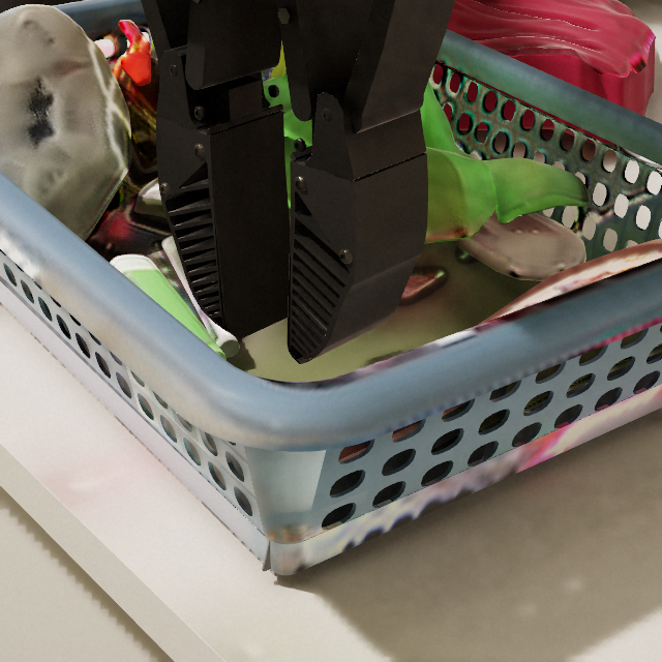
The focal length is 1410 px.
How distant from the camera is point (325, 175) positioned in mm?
345

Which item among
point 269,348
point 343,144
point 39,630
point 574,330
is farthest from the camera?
point 39,630

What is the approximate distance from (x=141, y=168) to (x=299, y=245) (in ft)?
0.598

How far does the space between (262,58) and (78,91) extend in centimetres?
14.6

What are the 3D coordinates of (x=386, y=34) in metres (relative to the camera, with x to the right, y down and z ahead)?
(0.012, -0.067, 0.318)

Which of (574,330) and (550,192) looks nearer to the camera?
(574,330)

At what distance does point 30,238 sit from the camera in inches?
15.36

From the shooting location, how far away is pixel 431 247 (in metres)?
0.468

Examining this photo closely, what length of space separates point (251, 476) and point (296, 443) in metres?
0.039

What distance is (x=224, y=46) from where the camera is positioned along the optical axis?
36.2cm

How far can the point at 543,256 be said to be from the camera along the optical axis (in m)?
0.450

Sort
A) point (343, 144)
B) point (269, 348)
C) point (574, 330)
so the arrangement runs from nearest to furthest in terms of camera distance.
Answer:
point (343, 144)
point (574, 330)
point (269, 348)

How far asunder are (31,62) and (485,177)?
16.8cm

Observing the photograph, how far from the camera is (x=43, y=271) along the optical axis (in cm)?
38.2

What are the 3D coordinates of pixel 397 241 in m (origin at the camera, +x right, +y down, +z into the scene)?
(0.017, -0.023, 0.357)

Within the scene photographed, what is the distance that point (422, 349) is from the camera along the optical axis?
34.3 centimetres

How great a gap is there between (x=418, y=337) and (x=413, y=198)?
0.312 ft

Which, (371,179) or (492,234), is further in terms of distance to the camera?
(492,234)

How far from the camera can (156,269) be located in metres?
0.477

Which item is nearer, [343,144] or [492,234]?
[343,144]

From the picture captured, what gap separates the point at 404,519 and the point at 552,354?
2.80 inches

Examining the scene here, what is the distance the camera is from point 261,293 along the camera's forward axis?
0.399 m

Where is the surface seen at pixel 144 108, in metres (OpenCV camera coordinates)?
(-0.070, -0.084, 0.529)
